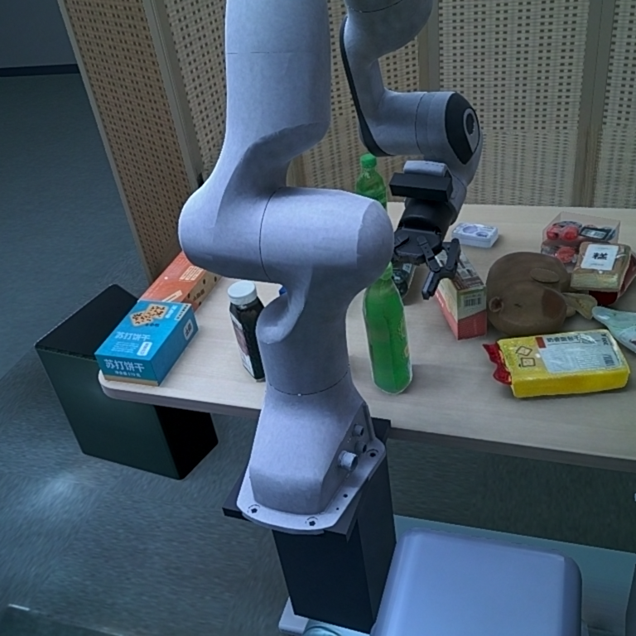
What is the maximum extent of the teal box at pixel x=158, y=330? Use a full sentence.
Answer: The overall length of the teal box at pixel x=158, y=330 works out to 17.8 cm.
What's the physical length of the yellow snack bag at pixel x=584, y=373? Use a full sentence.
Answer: Along its longest axis, the yellow snack bag at pixel x=584, y=373 measures 18.2 cm.
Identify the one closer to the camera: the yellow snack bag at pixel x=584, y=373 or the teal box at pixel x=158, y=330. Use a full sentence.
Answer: The yellow snack bag at pixel x=584, y=373 and the teal box at pixel x=158, y=330 differ in depth, and the closer of them is the yellow snack bag.
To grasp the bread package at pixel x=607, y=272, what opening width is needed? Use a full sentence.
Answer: The breadth of the bread package at pixel x=607, y=272 is about 7.8 cm.
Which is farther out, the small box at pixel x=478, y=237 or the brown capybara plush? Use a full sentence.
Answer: Comparing the brown capybara plush and the small box at pixel x=478, y=237, the more distant object is the small box.
